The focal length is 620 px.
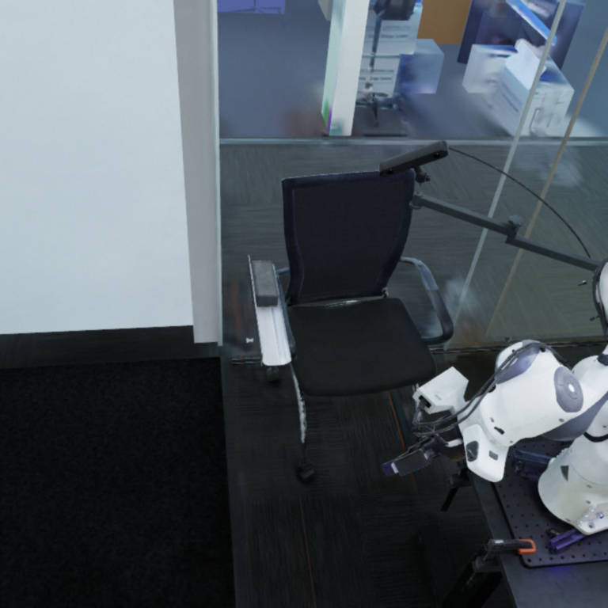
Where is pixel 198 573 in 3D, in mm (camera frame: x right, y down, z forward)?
(-334, 851, 1971)

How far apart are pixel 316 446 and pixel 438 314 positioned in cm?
69.1

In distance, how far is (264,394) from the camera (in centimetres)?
250.8

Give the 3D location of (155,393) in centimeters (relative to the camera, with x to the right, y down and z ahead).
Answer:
(-58.8, 35.6, 247.2)

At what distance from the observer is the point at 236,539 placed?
6.754 ft

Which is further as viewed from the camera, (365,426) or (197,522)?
(365,426)

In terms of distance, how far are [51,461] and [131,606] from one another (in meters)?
0.616

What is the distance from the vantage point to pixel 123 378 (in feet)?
8.261

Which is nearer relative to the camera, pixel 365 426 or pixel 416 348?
pixel 416 348

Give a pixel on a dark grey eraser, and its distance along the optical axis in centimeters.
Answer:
[268,288], 132.5 centimeters

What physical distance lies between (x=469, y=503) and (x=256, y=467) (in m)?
0.768

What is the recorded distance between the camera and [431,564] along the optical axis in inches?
77.89

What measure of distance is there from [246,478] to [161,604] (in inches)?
19.48

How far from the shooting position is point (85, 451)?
88.92 inches

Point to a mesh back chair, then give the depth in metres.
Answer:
(326, 224), 2.127 metres

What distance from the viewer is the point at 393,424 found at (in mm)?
2449

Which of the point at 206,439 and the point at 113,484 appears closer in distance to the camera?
the point at 113,484

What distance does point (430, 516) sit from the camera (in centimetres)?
217.3

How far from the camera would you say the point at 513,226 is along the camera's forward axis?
1477 millimetres
